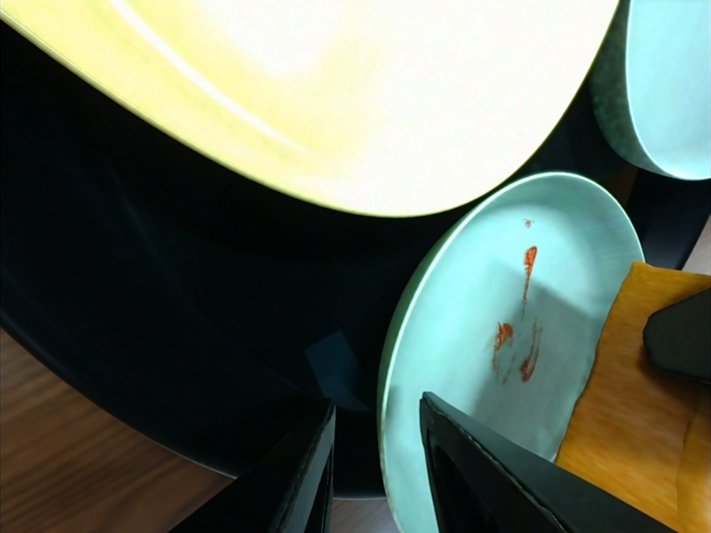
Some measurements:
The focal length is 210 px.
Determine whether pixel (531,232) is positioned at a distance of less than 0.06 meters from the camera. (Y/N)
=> N.
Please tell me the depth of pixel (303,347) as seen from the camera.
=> 8.6 centimeters from the camera.
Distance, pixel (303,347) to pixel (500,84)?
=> Just about 13.7 centimeters.
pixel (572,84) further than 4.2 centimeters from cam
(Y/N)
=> Y.
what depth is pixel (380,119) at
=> Depth: 6.9 centimeters.
